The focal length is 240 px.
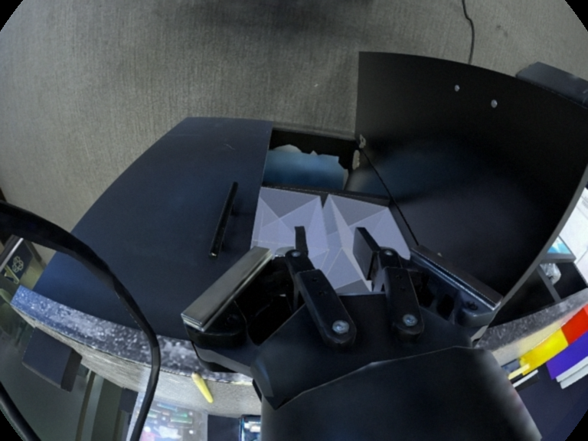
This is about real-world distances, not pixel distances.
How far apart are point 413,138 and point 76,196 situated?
5.385ft

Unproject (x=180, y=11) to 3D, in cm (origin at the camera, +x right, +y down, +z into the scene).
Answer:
(-40.2, -74.0, 55.4)

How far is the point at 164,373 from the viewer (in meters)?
0.168

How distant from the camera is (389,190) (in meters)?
0.530

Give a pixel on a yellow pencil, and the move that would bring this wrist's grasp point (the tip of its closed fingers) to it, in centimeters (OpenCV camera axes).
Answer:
[204,388], offset (-10.5, 13.7, -0.5)

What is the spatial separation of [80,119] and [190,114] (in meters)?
0.619

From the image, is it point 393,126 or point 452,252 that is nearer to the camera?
point 452,252

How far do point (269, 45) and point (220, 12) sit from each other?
219 mm

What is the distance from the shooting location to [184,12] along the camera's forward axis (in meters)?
0.561

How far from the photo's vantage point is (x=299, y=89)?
78.3 centimetres

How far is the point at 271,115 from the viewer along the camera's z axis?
0.847 meters

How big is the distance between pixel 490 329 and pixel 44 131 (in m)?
1.826

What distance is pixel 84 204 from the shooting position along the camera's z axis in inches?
41.80

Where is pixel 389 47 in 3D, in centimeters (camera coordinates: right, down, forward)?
(34.5, -62.5, 66.8)

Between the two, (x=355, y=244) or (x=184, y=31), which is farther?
(x=184, y=31)

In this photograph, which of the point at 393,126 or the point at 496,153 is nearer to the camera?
the point at 496,153

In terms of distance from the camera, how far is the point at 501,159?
18.3 cm

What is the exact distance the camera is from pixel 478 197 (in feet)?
0.760
